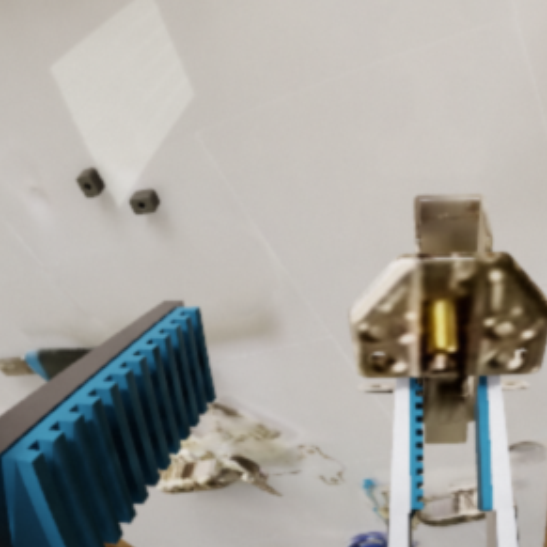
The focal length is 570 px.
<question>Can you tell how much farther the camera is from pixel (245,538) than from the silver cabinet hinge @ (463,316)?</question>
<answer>0.447 metres</answer>
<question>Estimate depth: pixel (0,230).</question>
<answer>0.313 metres</answer>
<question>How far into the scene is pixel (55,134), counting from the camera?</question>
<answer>0.258 metres</answer>
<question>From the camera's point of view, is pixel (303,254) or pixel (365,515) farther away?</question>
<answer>pixel (365,515)</answer>
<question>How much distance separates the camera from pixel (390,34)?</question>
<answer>0.196 metres</answer>
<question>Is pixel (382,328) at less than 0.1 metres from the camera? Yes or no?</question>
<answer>no</answer>
